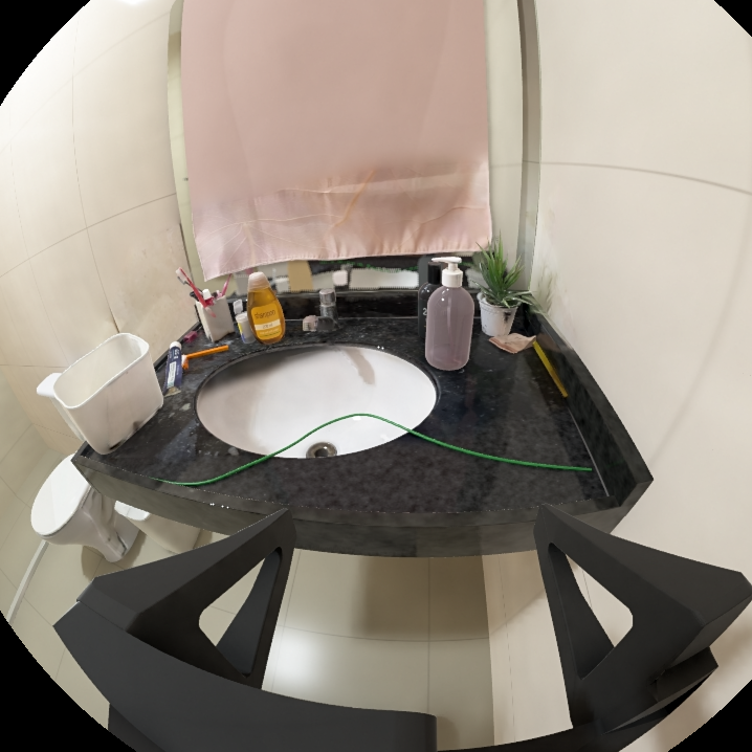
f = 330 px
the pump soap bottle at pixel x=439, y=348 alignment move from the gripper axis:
right 3.9 centimetres, down 2.7 centimetres
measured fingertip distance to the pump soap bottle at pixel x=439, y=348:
40.5 centimetres
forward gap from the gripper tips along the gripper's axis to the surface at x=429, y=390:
41.0 centimetres
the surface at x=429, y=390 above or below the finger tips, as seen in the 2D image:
above
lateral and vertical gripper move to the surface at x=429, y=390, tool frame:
right 2.6 centimetres, down 9.8 centimetres
